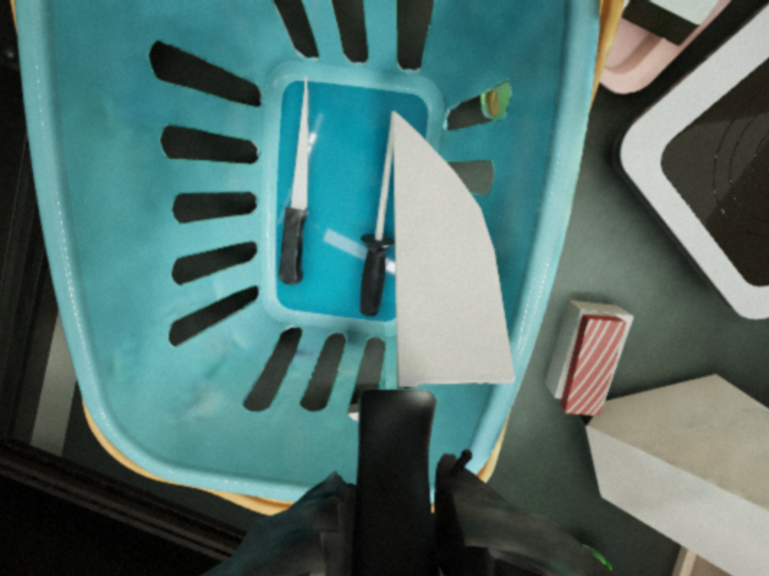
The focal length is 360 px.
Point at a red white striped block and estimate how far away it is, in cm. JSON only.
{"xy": [609, 334], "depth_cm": 23.8}
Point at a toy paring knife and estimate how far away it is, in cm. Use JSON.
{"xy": [293, 214], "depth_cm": 24.2}
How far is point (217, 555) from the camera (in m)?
0.338
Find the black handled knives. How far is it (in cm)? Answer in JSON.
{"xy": [442, 238], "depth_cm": 8.9}
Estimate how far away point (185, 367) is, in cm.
20.3
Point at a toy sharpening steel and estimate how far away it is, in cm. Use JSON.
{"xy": [370, 292], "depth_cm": 25.1}
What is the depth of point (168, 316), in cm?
19.0
